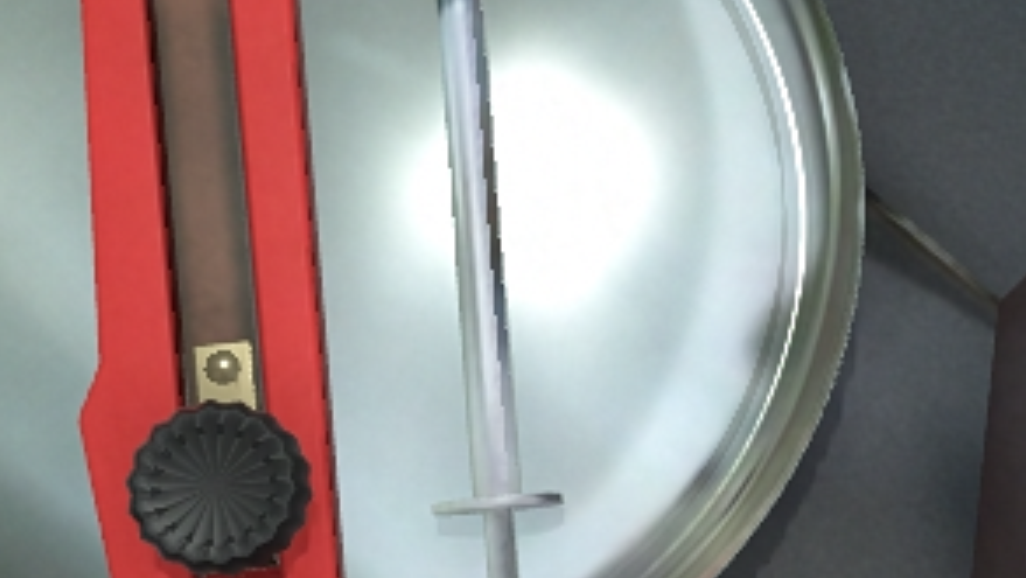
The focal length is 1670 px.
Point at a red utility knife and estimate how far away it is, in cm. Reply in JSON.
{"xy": [176, 201], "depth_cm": 22.2}
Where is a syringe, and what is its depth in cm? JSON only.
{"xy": [481, 369], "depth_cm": 22.1}
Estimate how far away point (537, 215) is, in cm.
23.2
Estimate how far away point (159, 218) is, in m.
0.217
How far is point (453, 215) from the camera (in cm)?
22.5
